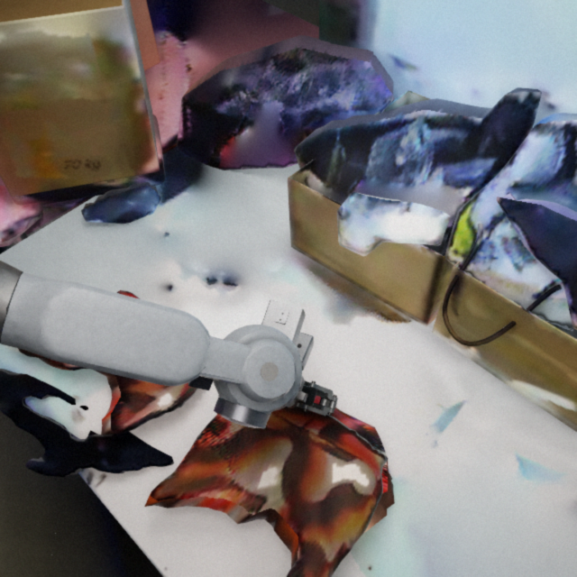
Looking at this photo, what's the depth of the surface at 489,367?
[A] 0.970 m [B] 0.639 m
[A]
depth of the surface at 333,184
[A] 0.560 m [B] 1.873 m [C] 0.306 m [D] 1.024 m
[D]
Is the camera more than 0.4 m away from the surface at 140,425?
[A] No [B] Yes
[B]
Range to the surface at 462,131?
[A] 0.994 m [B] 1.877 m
[A]
